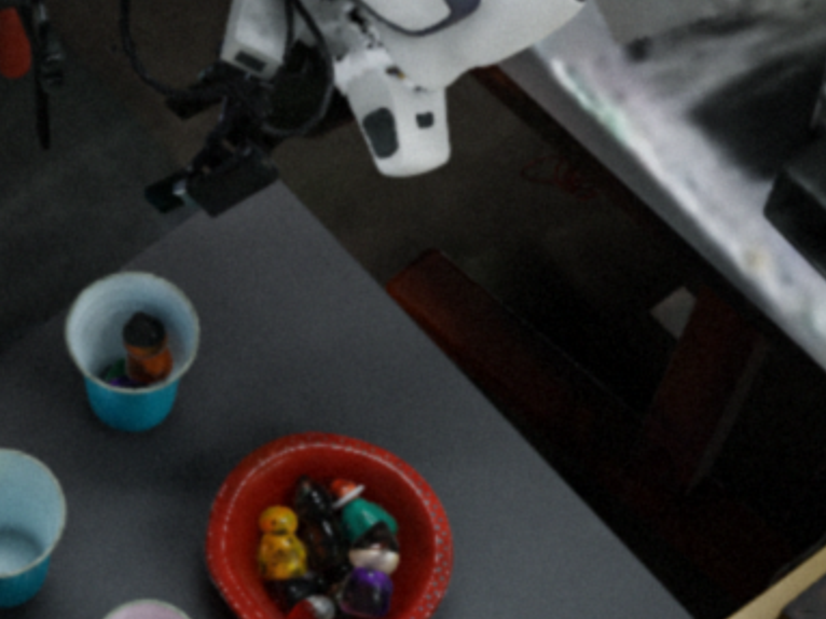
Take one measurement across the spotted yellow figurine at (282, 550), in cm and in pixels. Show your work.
Physical size ≈ 5.3 cm
Opposite edges: (282, 506), (282, 579)
Size in the image = 579 - 506 = 73 px
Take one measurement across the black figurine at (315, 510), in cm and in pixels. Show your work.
Physical size ≈ 7.1 cm
Opposite edges: (303, 474), (333, 564)
Size in the image = √((333 - 303)² + (564 - 474)²) = 95 px
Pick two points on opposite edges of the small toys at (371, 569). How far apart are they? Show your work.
Physical size ≈ 7.1 cm
Opposite edges: (362, 616), (381, 520)
Size in the image = √((381 - 362)² + (616 - 520)²) = 98 px
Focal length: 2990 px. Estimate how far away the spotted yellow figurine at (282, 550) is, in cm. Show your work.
Distance from the camera = focal length × physical size / size in the image = 2990 × 5.3 / 73 = 217.1 cm
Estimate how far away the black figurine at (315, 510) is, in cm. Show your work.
Distance from the camera = focal length × physical size / size in the image = 2990 × 7.1 / 95 = 223.5 cm
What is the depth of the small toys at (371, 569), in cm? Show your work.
Distance from the camera = focal length × physical size / size in the image = 2990 × 7.1 / 98 = 216.6 cm
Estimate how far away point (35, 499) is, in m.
2.15
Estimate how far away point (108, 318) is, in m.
2.22
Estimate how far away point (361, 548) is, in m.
2.16
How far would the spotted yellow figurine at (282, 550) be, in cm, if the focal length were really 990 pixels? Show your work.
Distance from the camera = focal length × physical size / size in the image = 990 × 5.3 / 73 = 71.9 cm
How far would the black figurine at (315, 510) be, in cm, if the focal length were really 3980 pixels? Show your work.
Distance from the camera = focal length × physical size / size in the image = 3980 × 7.1 / 95 = 297.5 cm
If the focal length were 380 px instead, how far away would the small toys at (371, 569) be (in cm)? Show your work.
Distance from the camera = focal length × physical size / size in the image = 380 × 7.1 / 98 = 27.5 cm
